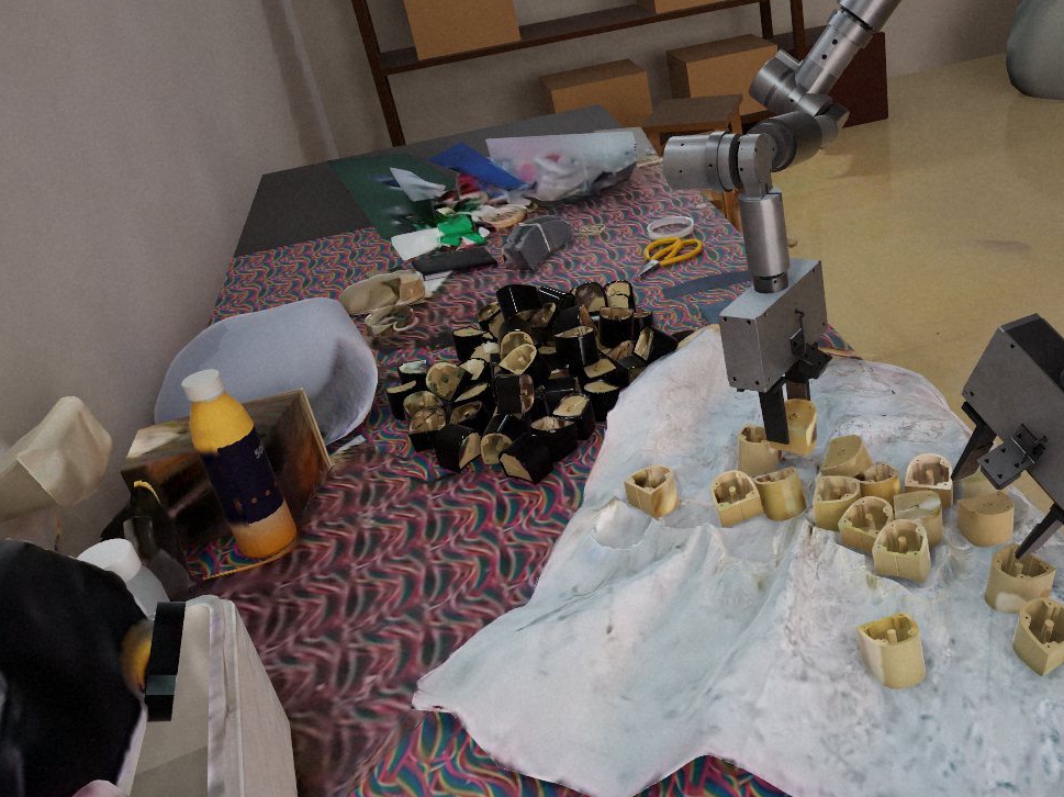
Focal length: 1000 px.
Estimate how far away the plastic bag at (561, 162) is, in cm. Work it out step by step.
Real size: about 13.1 cm
Edges: (560, 135), (564, 199)
Apparent size = sqrt((564 - 560)^2 + (199 - 135)^2) = 64 px
Distance = focal length * real size / apparent size = 1000 * 13.1 / 64 = 204.7 cm
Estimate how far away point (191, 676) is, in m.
0.84
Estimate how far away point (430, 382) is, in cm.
134.3
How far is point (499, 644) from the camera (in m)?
0.88
